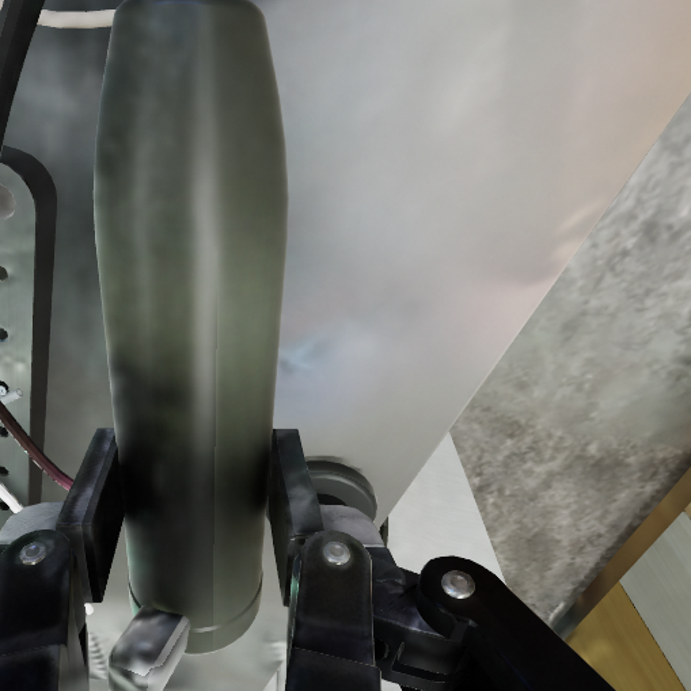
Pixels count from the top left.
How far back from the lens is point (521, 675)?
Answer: 2.8 inches
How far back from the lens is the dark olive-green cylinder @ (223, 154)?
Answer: 3.0 inches
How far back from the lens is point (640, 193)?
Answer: 47.8 inches
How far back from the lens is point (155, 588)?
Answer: 4.4 inches
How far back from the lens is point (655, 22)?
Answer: 6.2 inches
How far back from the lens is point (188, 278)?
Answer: 3.2 inches
